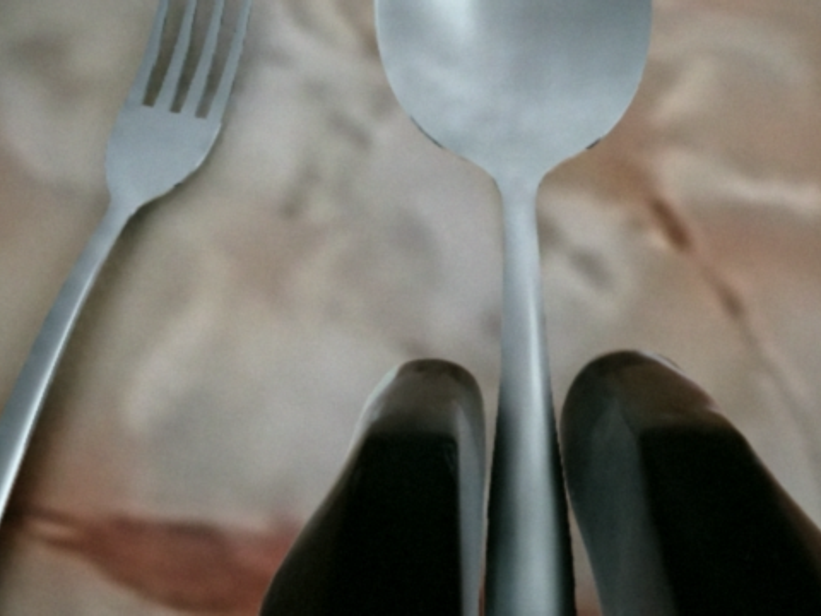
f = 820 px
Should you shift left or right to be lined up with the silver fork near (153, 151)? Answer: left
If the end effector travels 33 mm straight along where it's pointed, does it stop short of the silver fork near (153, 151)? Answer: yep
In the end effector frame, what up/down move lines me up with the silver fork near (153, 151) (millimeters)? Answer: 9 mm up
